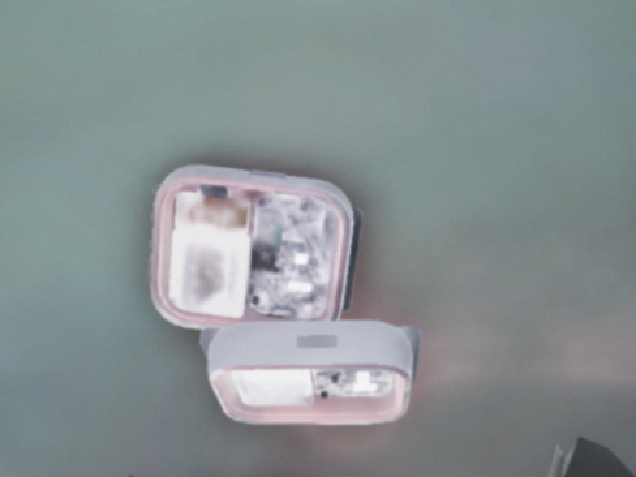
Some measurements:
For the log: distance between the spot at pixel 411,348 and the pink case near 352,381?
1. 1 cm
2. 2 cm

2.

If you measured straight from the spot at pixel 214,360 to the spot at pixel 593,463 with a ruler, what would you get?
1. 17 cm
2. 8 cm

2.

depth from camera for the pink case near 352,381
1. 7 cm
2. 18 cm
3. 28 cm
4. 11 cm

2.

